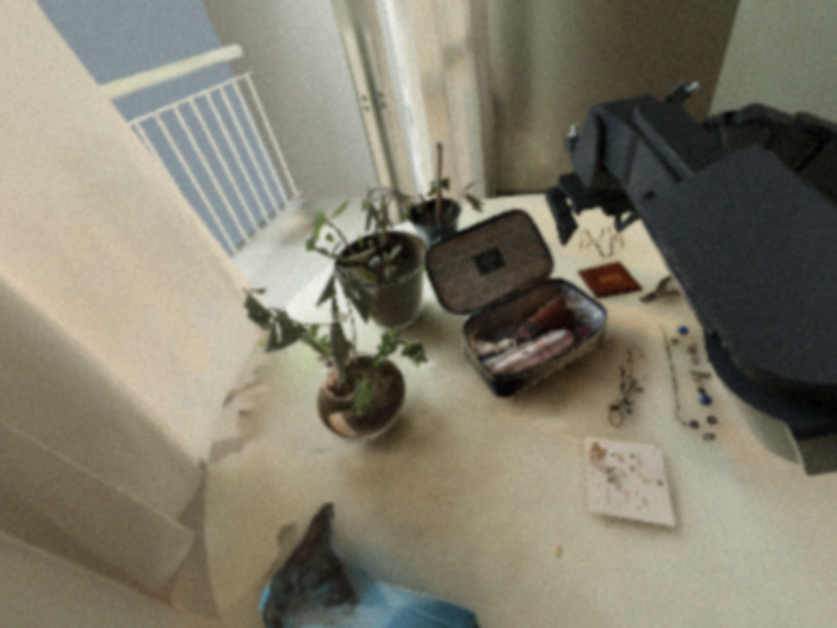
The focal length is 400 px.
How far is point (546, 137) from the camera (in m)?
2.12
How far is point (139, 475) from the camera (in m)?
0.43
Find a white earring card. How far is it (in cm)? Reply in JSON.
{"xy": [637, 467], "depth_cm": 43.2}
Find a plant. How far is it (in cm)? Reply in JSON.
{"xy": [395, 292], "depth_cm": 57.6}
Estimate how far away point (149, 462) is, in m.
0.43
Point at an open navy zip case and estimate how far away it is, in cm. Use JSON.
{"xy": [464, 268], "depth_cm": 59.9}
